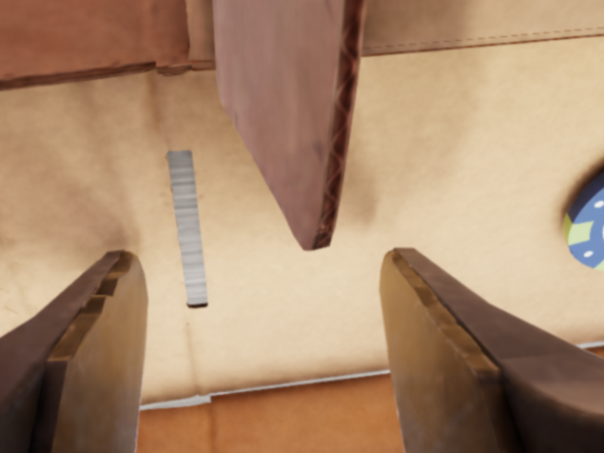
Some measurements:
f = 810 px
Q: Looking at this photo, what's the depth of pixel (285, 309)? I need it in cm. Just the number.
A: 18.0
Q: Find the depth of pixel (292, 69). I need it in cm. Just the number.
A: 4.9
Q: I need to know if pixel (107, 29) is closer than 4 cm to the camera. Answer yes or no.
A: no
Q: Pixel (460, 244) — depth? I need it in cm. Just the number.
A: 17.1
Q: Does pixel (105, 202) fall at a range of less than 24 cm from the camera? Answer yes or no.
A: yes
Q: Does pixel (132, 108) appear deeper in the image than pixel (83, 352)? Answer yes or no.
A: yes
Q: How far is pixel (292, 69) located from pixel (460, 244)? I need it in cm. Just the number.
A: 12.8
